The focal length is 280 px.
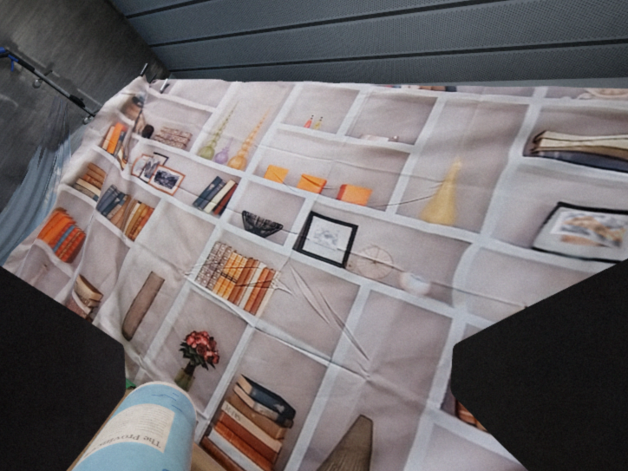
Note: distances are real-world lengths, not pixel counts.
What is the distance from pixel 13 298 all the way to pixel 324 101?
782mm

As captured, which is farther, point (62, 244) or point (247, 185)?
point (62, 244)

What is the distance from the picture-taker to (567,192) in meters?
0.551

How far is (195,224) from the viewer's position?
675mm

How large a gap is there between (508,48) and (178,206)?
152.2 cm

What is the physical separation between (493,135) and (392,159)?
18.7cm

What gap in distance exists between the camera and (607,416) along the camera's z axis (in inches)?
1.71

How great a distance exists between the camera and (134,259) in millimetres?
661

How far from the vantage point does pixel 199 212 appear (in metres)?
0.686

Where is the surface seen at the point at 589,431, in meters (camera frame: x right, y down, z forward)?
(0.035, 0.026, 0.045)

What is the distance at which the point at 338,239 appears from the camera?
59.7 centimetres

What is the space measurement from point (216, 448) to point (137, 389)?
0.195 meters

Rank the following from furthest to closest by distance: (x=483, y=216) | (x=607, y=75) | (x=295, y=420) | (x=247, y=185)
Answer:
(x=607, y=75), (x=247, y=185), (x=483, y=216), (x=295, y=420)

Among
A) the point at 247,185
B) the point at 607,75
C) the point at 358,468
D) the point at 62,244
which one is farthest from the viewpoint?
the point at 607,75

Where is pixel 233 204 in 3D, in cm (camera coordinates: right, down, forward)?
(-20.9, -7.9, 67.5)

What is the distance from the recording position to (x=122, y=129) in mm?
854

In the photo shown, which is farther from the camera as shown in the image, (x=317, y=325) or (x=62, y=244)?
(x=62, y=244)

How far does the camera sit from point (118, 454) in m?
0.239

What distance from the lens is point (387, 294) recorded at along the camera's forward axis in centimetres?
54.4

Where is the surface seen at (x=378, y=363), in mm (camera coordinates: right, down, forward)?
(97, 212, 505)

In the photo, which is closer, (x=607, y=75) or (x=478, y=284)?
(x=478, y=284)

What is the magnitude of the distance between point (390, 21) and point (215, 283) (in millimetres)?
1426

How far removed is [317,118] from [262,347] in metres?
0.554
